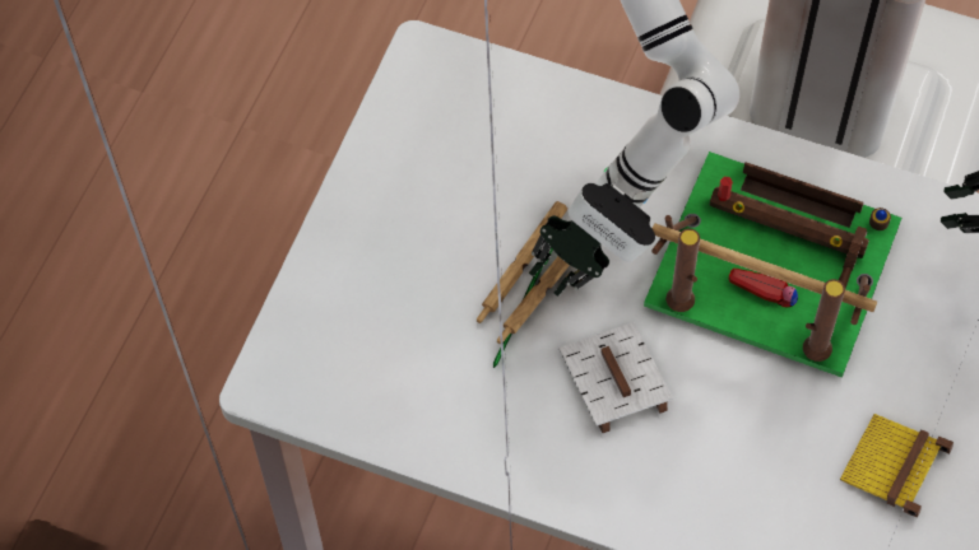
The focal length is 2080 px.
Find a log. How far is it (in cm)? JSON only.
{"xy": [783, 219], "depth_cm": 251.5}
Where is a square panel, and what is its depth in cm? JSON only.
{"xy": [609, 358], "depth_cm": 244.7}
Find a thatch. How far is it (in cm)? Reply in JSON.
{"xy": [885, 469], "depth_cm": 238.9}
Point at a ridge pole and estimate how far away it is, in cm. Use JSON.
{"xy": [788, 278], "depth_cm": 237.6}
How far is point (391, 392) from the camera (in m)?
2.455
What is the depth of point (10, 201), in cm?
344.3
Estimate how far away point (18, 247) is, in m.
3.402
